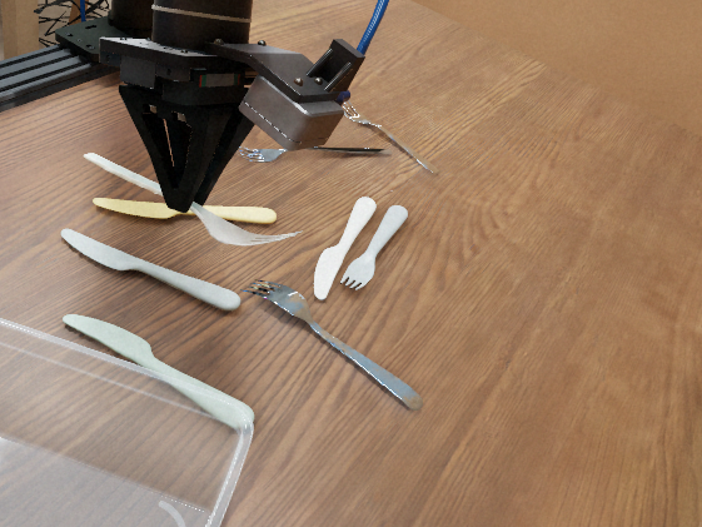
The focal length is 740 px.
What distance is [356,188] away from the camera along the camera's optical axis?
0.822 metres

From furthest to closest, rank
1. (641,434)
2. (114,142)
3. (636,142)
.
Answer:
(636,142) > (114,142) > (641,434)

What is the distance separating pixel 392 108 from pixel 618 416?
1.664 feet

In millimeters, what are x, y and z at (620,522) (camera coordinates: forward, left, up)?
(571, -204, -195)

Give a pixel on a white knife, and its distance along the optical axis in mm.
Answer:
[330, 268], 703 mm

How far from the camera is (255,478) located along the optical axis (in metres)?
0.531

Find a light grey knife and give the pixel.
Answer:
[118,259]

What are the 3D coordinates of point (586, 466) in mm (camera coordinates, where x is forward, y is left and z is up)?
(604, -190, -162)

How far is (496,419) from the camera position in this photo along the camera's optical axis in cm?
61.8

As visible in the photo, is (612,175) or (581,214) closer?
(581,214)

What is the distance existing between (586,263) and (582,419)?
0.748ft

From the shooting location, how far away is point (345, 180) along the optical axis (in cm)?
82.8

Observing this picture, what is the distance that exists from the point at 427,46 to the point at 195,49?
0.815m

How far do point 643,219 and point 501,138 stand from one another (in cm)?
21.3

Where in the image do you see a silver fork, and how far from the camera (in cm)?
[282,294], 64.7 cm

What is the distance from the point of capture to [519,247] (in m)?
0.808

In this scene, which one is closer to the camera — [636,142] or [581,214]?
[581,214]

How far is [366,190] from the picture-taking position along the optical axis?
2.699ft

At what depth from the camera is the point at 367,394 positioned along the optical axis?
1.994 ft

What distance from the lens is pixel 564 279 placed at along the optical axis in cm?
78.3
